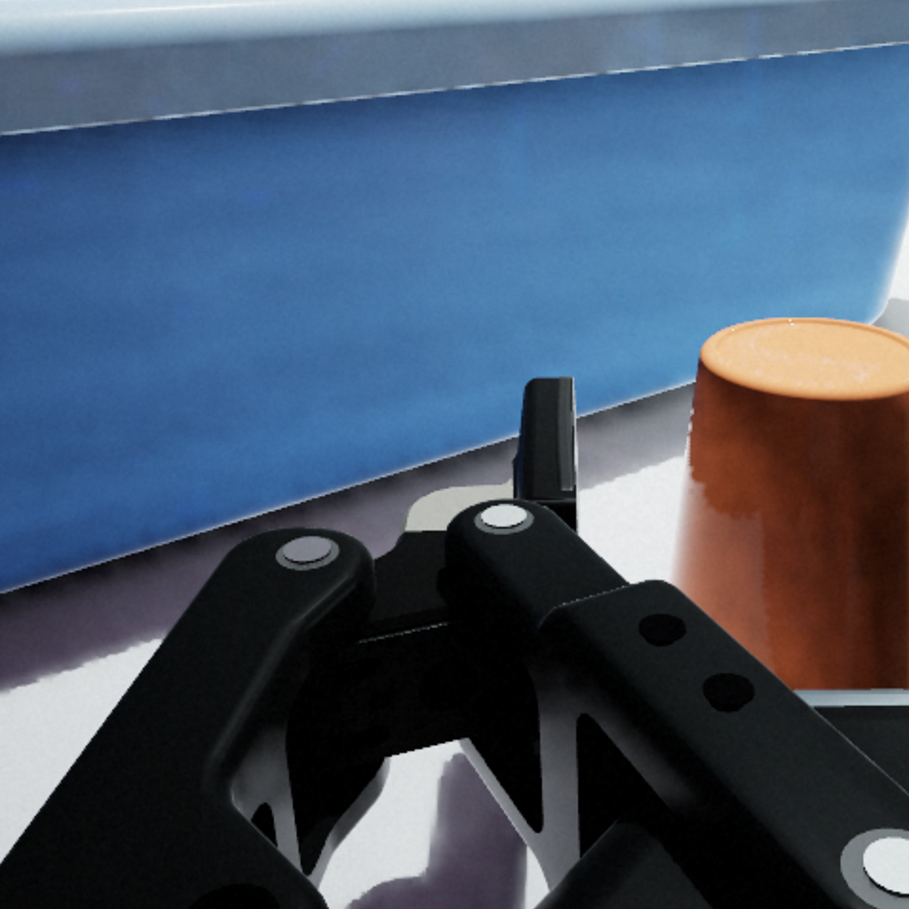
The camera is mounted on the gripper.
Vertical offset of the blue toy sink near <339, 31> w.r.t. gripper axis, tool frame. 4.8 cm up
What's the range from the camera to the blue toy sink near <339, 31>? 18.9 cm
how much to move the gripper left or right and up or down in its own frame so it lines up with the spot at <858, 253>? 4.1 cm right, 2.0 cm down
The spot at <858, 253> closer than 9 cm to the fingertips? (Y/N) N
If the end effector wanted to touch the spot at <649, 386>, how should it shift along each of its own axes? 1.5 cm left, 4.0 cm down, 10.7 cm forward
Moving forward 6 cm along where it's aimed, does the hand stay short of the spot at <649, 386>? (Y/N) Y
